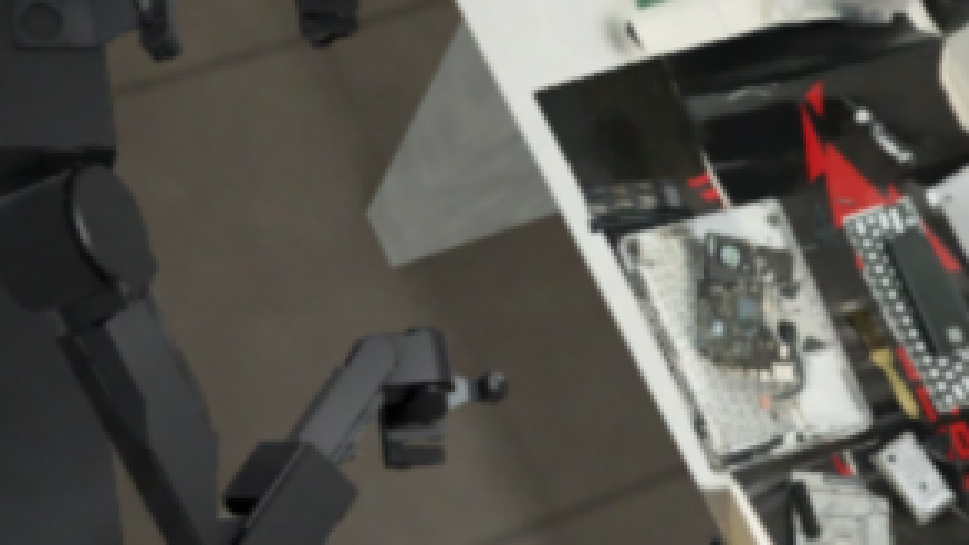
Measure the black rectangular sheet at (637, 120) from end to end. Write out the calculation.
True size ≈ 15.5 cm
Edges: (615, 76), (666, 178)
Size in pixels = √((666 - 615)² + (178 - 76)²) = 114 px
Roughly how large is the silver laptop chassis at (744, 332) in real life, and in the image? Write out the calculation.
True size ≈ 33.4 cm
Edges: (696, 217), (794, 451)
Size in pixels = √((794 - 696)² + (451 - 217)²) = 254 px
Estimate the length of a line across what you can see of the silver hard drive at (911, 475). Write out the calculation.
True size ≈ 10.9 cm
Edges: (889, 444), (938, 514)
Size in pixels = √((938 - 889)² + (514 - 444)²) = 85 px
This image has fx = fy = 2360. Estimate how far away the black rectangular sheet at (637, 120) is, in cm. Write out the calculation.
Depth = focal length · true size / size in pixels = 2360 · 15.5 / 114 = 320.9 cm
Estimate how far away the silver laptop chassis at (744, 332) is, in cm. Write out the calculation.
Depth = focal length · true size / size in pixels = 2360 · 33.4 / 254 = 310.3 cm
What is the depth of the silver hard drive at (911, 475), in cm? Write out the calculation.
Depth = focal length · true size / size in pixels = 2360 · 10.9 / 85 = 302.6 cm
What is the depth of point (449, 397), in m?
2.57
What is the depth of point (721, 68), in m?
3.15
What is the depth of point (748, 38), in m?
3.18
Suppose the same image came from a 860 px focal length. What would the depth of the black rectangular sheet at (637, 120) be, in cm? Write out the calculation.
Depth = focal length · true size / size in pixels = 860 · 15.5 / 114 = 116.9 cm
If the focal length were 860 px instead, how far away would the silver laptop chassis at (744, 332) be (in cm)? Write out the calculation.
Depth = focal length · true size / size in pixels = 860 · 33.4 / 254 = 113.1 cm
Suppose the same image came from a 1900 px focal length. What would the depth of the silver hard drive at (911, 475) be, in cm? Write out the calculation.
Depth = focal length · true size / size in pixels = 1900 · 10.9 / 85 = 243.6 cm
